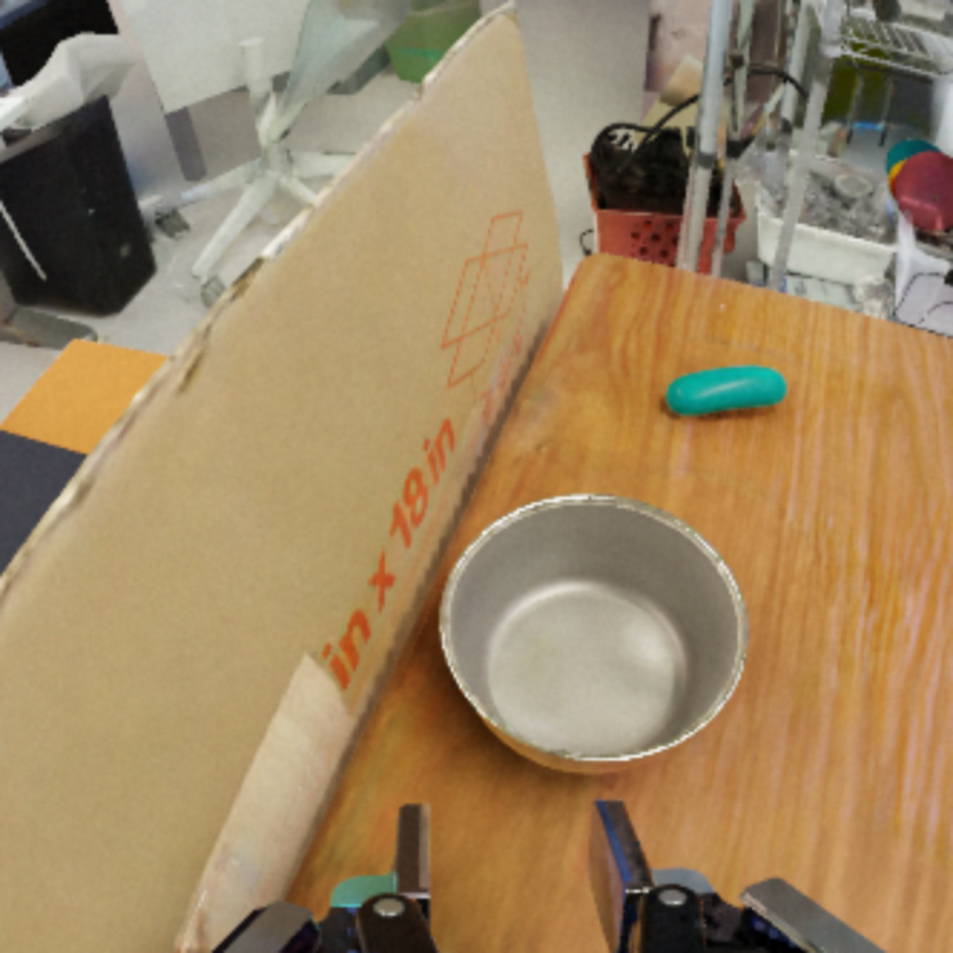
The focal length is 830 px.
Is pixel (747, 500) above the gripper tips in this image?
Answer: Yes.
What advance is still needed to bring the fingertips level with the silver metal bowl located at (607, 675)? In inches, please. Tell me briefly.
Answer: 6.2 in from the fingertips.
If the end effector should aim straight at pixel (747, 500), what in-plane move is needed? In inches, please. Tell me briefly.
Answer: 5.5 in right and 1.6 in up.
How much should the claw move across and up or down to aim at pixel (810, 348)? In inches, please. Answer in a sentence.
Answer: Shift 8.4 in right and 4.8 in up.
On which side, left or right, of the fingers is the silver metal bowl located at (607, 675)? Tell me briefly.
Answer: Looks like right.
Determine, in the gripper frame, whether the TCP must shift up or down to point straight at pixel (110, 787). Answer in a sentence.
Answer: For pointing at pixel (110, 787), the required vertical shift in the gripper frame is down.
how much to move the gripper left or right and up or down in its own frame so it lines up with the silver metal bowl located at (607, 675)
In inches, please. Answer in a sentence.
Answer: The gripper should go 2.2 in right and 0.9 in down.
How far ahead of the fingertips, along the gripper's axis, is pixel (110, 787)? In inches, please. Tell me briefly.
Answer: Roughly 1.8 in.
